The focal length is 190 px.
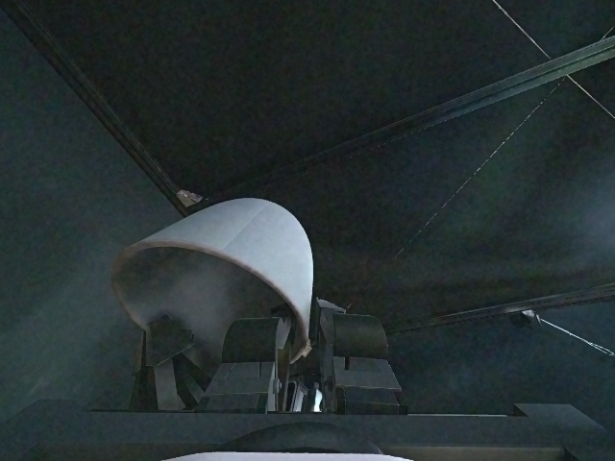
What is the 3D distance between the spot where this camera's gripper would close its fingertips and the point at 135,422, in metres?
0.11

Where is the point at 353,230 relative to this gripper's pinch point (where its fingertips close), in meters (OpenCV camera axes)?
(0.105, -0.061, 0.282)

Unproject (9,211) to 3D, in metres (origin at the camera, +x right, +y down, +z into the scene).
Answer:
(-0.278, -0.017, 0.175)

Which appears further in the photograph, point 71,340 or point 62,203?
point 62,203

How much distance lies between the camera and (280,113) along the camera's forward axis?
1.042ft

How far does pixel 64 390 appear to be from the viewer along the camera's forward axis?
0.17 meters

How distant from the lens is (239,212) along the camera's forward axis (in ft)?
0.40

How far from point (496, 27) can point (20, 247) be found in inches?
22.93

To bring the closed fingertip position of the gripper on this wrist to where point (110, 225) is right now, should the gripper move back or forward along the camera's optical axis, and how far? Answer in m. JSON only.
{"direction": "forward", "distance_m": 0.103}

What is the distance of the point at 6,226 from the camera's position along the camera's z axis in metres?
0.17

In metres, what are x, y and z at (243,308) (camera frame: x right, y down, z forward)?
(-0.064, 0.078, 0.188)

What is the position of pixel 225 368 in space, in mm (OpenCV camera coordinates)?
(-28, 47, 64)

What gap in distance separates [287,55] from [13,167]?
0.33m

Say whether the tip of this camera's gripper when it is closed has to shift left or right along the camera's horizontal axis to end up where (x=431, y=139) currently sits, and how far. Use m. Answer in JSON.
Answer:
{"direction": "right", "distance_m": 0.210}

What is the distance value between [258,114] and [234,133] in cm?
5.6

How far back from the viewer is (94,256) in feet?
0.73

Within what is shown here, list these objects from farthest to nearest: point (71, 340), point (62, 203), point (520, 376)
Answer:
point (520, 376) → point (62, 203) → point (71, 340)

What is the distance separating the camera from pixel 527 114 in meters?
0.30

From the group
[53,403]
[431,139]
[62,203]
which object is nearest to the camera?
[53,403]

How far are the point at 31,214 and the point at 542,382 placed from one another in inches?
36.80

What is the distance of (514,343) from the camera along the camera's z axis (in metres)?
0.51

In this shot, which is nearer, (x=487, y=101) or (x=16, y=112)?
(x=16, y=112)

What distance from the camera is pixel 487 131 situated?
311 mm

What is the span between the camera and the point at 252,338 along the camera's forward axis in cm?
6.8

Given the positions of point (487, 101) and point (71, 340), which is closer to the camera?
point (71, 340)

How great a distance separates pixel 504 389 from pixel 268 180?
2.373ft

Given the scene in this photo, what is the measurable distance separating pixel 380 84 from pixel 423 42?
6.4cm
